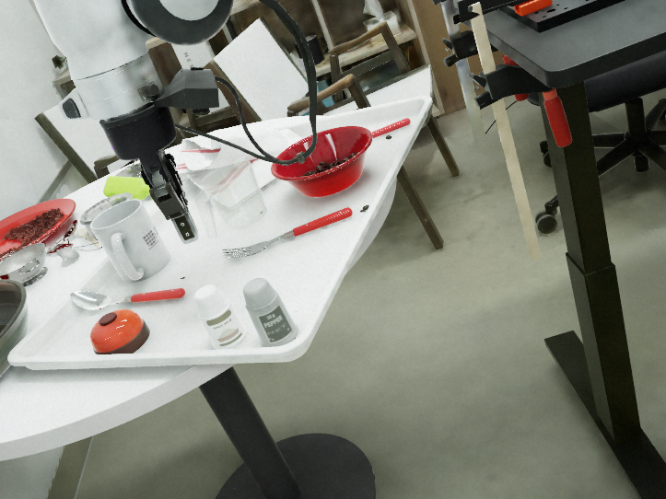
Which of these two is further from the camera: the small white bottle at (225, 330), the white mug at (129, 240)?
1. the white mug 2. the small white bottle
Answer: 1
Measure how much further back the surface at (640, 432) is relative to the red handled utensil at (292, 233).
1. 62 cm 2. 32 cm 3. 44 cm 4. 87 cm
Answer: 2
How far is the surface at (52, 122) from me, looking through this camera?
1. 129 cm 2. 232 cm 3. 419 cm
Answer: 2
Is the red handled spoon at (88, 303) at less than 170 cm from the camera?
1. No 2. Yes
Answer: 2
Tell me how far into the scene the grey shaker at (266, 310) sits, measured from the camera.
1. 302 cm 2. 70 cm 3. 185 cm 4. 114 cm
Answer: 2
Between the surface at (449, 364) and the red-orange dome at (104, 341), what's closest to the camera?
1. the surface at (449, 364) 2. the red-orange dome at (104, 341)
Answer: 2
Along the viewing direction, how far away is the surface at (39, 443)?
1. 76 cm 2. 49 cm
Answer: 1
Depth difference? the surface at (648, 207) vs. the surface at (501, 492).
1. 31 cm 2. 130 cm 3. 268 cm 4. 63 cm
Answer: 4
